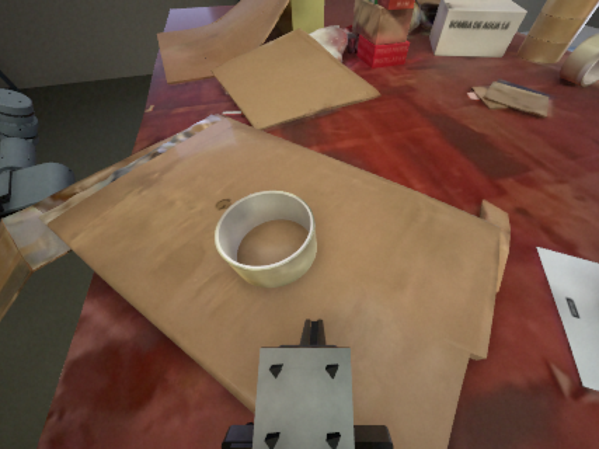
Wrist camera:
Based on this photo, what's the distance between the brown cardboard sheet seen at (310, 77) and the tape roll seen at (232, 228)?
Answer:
17.4 inches
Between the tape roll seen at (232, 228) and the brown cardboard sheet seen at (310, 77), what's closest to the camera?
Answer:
the tape roll
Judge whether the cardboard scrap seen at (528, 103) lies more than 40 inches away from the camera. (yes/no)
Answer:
no
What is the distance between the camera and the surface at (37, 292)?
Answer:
55.5 inches
